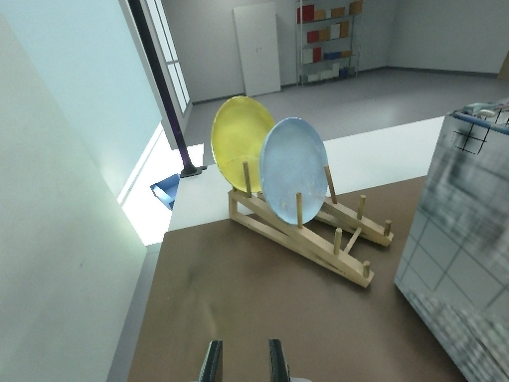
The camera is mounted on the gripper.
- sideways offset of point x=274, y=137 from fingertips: Right: 3.8 centimetres.
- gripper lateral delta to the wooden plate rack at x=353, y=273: Right: 15.3 centimetres.
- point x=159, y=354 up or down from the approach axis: Down.
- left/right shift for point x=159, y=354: Left: 12.4 centimetres.
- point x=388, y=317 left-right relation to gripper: Right.
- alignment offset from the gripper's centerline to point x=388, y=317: Right: 18.4 centimetres, down: 5.3 centimetres.
